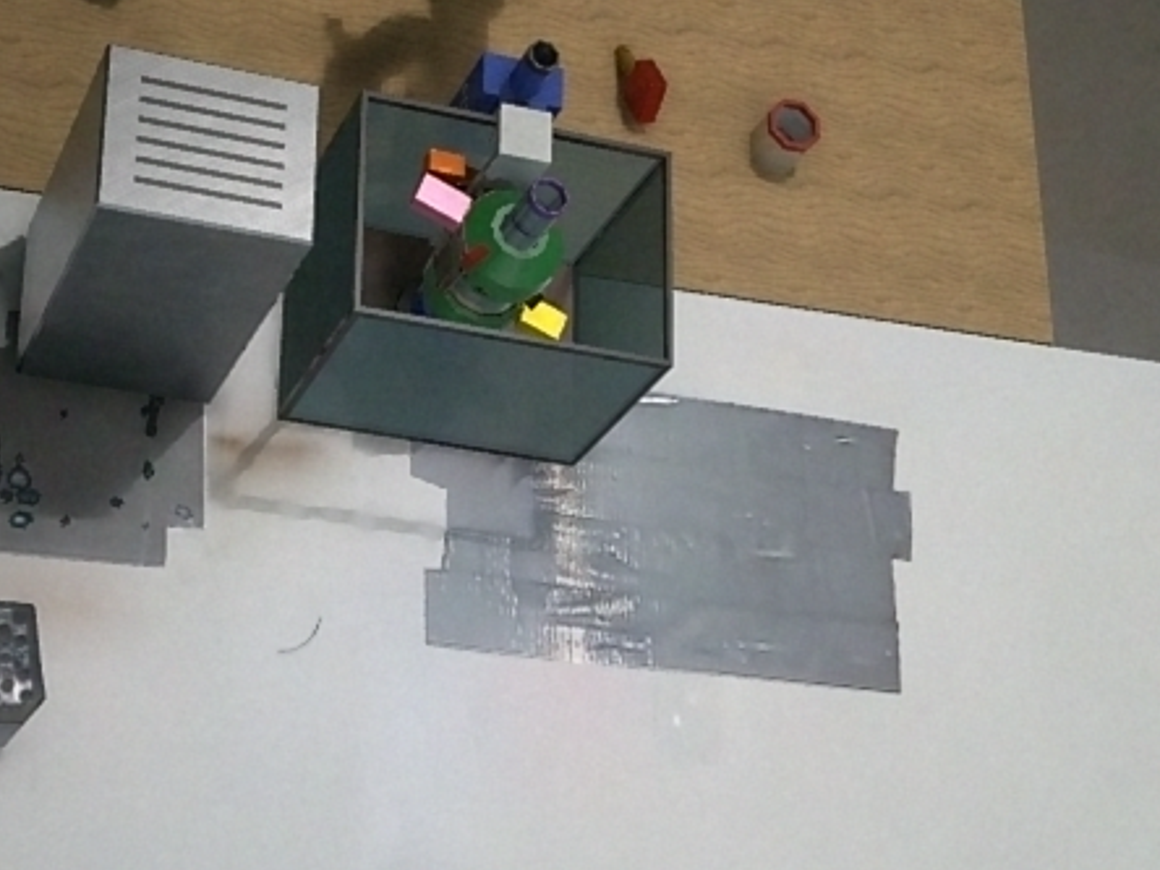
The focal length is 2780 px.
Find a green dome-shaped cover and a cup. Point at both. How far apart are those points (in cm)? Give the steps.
Green dome-shaped cover: pixel (518, 273), depth ≈ 161.0 cm
Cup: pixel (790, 129), depth ≈ 189.6 cm
Offset across the image ≈ 22.1 cm
Depth offset = 189.6 − 161.0 = 28.6 cm
Total distance = √(offset across the image² + depth offset²) = √(22.1² + 28.6²) = 36.1 cm
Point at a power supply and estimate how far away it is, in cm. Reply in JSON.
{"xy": [194, 173], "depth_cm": 146.9}
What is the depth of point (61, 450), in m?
1.63
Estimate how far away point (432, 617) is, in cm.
168.5
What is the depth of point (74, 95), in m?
1.71
